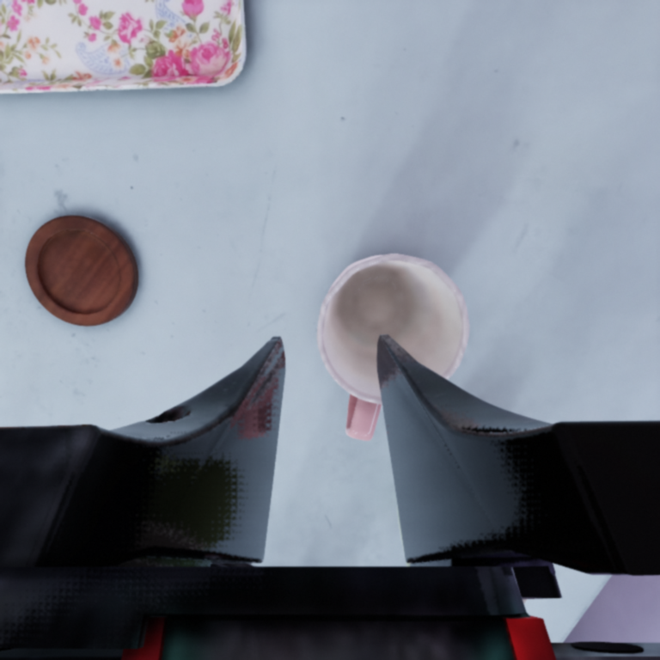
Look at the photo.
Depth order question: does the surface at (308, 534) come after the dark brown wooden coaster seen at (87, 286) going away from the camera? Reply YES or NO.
YES

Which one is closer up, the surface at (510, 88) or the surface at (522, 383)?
the surface at (510, 88)

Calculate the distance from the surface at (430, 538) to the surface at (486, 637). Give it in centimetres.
6.2 centimetres

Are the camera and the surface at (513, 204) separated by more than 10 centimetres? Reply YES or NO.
YES

